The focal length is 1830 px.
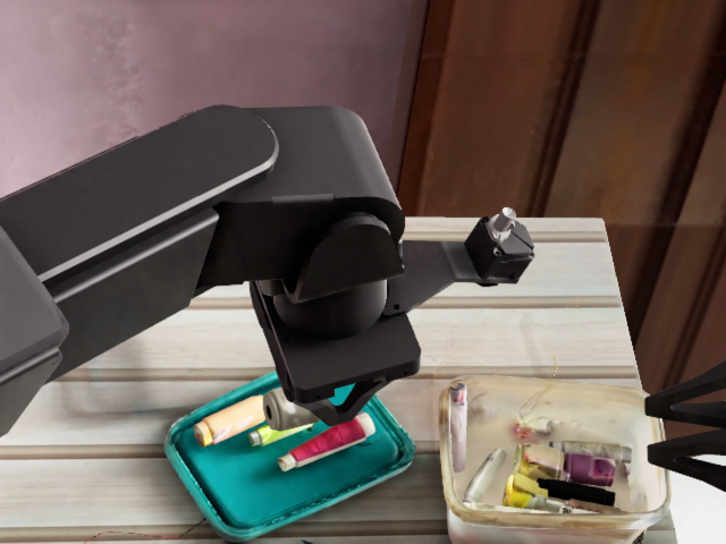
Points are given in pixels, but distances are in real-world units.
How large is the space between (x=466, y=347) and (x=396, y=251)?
0.323 metres

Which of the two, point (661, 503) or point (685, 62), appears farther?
point (685, 62)

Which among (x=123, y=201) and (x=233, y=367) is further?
(x=233, y=367)

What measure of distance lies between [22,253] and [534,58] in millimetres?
824

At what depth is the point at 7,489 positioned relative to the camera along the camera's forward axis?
105.3 centimetres

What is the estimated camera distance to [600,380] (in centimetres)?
115.1

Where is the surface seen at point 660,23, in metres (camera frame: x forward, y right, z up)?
(1.498, 0.243, 0.203)

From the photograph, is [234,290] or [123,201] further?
[234,290]

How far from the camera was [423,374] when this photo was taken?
1.139 meters

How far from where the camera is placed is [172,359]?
112.7 cm

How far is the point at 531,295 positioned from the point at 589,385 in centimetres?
13.3

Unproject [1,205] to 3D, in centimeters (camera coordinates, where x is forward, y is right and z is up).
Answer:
(73.8, -14.6, 2.7)

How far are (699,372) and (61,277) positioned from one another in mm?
1289

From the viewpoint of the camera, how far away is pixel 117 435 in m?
1.085

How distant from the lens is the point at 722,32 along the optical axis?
1.529 meters

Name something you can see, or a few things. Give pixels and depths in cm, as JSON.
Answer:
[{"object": "orange thread spool", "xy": [245, 418], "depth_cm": 107.2}, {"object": "beige thread spool", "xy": [543, 462], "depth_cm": 107.7}, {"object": "purple thread spool", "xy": [591, 469], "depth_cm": 108.2}, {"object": "slender pale thread spool", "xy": [481, 474], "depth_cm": 107.8}, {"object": "black thread spool", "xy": [605, 499], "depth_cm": 107.6}, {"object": "crimson thread spool", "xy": [315, 450], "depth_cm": 106.5}]

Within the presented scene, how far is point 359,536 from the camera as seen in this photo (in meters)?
1.056

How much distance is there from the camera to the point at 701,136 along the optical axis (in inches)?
64.03
